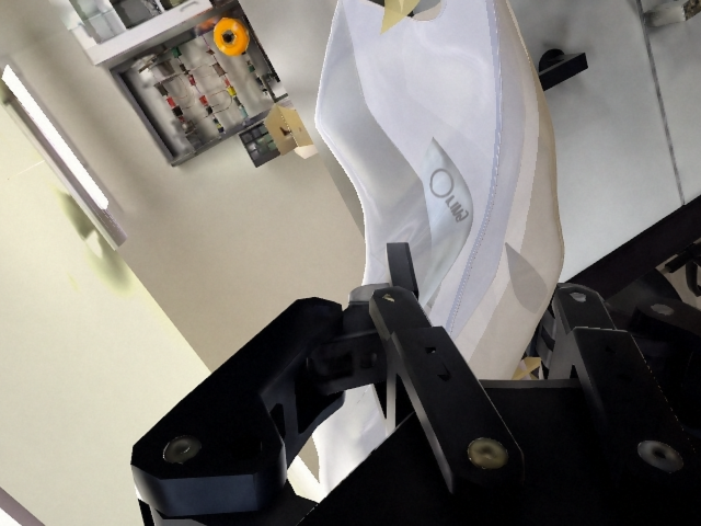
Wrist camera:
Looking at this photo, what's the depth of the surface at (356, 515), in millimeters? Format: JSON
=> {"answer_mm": 73}
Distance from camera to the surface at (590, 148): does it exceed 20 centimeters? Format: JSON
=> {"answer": true}
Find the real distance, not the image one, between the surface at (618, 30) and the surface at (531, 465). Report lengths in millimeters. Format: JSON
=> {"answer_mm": 383}
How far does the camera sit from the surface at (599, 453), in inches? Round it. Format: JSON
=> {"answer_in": 3}
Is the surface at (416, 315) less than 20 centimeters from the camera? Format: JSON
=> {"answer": true}
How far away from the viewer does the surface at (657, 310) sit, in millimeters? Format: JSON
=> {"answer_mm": 117}
